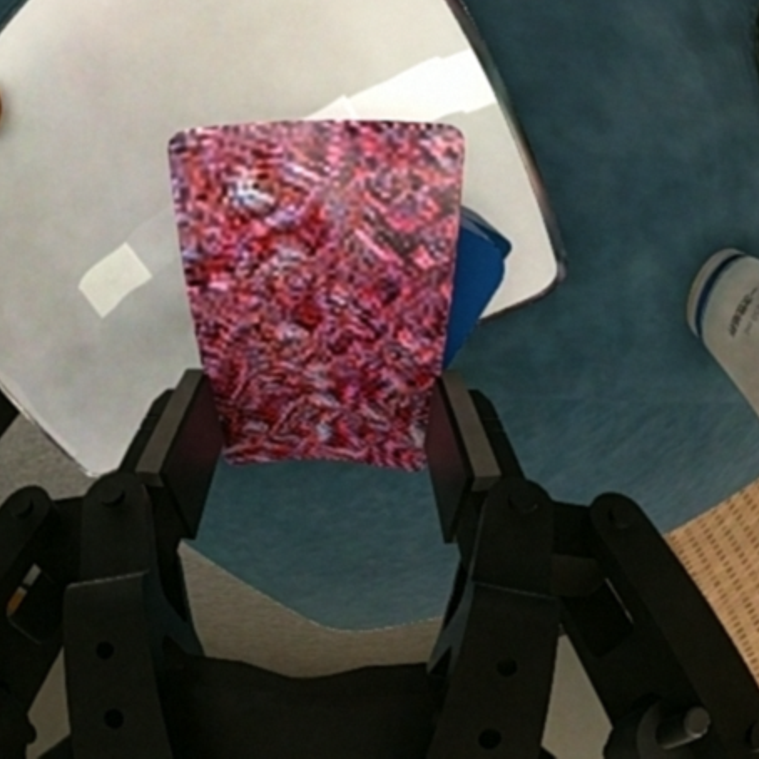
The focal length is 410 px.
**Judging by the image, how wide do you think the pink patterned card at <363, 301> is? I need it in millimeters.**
56 millimetres

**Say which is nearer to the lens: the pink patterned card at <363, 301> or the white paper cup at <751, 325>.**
the pink patterned card

